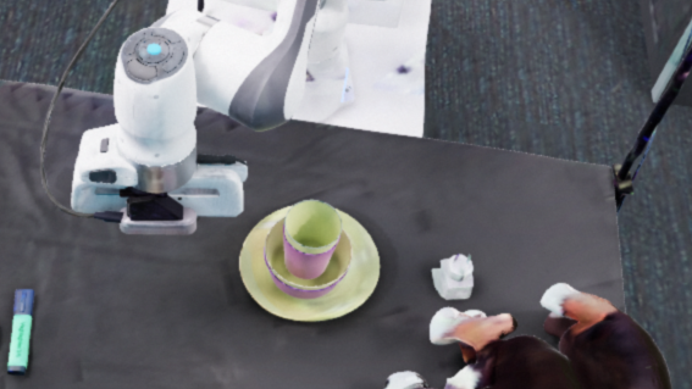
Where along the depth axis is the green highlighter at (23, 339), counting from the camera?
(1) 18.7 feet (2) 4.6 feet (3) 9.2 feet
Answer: (2)
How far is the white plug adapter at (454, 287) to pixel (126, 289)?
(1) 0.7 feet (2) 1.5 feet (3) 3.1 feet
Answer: (2)
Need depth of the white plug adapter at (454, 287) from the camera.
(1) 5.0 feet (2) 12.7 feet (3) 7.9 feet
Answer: (1)
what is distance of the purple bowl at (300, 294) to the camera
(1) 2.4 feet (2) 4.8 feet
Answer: (2)
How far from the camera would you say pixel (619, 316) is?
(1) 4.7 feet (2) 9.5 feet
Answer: (1)
